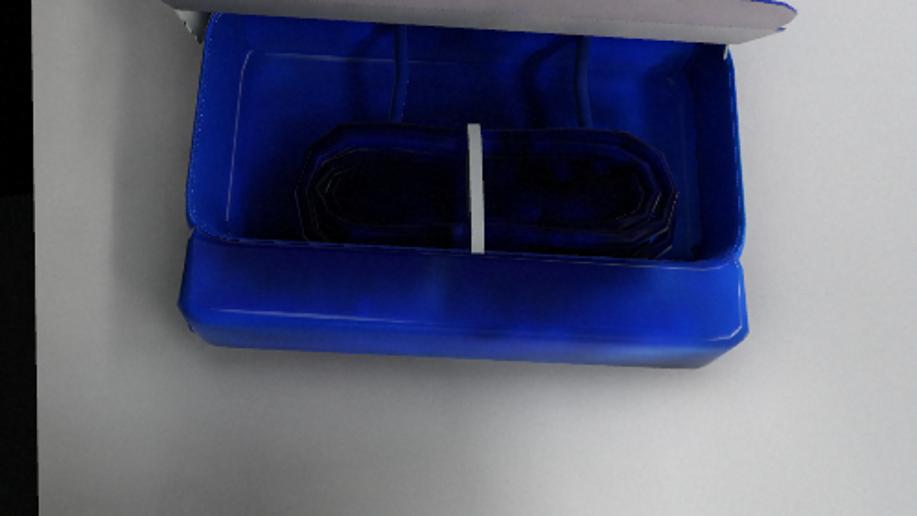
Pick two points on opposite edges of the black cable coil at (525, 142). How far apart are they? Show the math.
True size ≈ 6.1 cm
Edges: (327, 131), (661, 151)
Apparent size = √((661 − 327)² + (151 − 131)²) = 335 px
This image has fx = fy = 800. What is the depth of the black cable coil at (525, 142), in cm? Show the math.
Depth = focal length × true size ÷ apparent size = 800 × 6.1 ÷ 335 = 14.6 cm
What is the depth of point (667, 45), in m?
0.157
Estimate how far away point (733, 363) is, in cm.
15.1
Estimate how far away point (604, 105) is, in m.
0.162
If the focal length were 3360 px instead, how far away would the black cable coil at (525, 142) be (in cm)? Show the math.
Depth = focal length × true size ÷ apparent size = 3360 × 6.1 ÷ 335 = 61.2 cm
